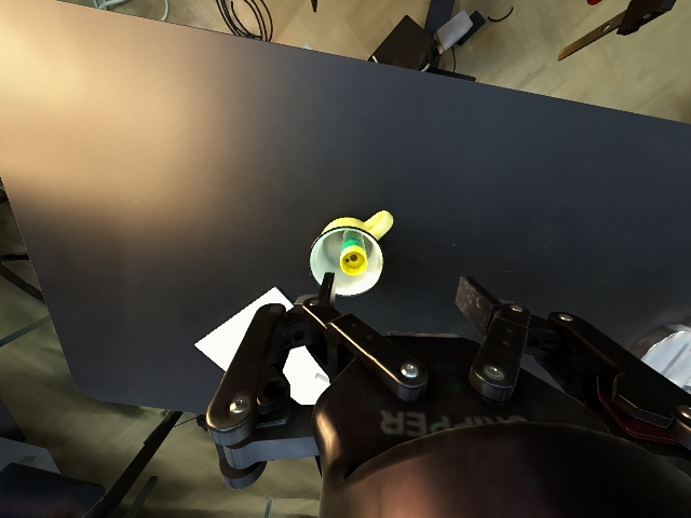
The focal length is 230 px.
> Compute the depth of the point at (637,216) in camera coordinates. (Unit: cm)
Roughly 33.9 cm
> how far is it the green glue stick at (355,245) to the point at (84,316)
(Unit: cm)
Roughly 54.5 cm
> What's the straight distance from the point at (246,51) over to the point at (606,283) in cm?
Roughly 63.7 cm
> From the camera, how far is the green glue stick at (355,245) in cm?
Roughly 25.7 cm
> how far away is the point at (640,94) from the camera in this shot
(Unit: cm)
Roughly 88.7 cm
